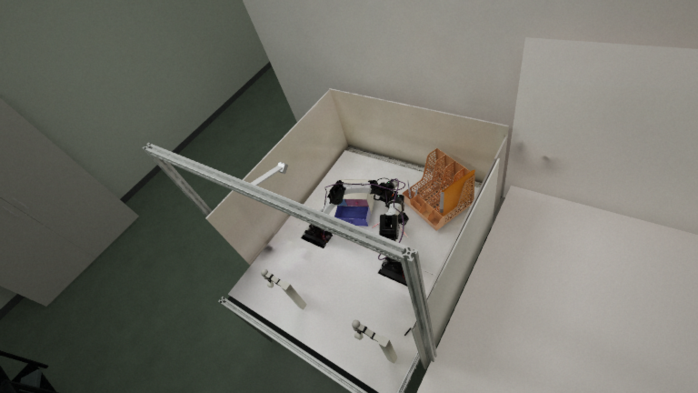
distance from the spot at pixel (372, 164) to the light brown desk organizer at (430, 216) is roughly 0.69 m
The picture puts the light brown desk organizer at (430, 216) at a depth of 2.27 m.
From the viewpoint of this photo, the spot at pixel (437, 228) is 2.24 m away.
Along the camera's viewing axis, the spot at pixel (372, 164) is 2.74 m out.
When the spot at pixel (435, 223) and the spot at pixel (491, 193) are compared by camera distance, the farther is the spot at pixel (435, 223).
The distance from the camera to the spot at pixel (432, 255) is 2.15 m.
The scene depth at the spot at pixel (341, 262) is 2.27 m.
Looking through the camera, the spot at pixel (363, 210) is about 2.48 m away.
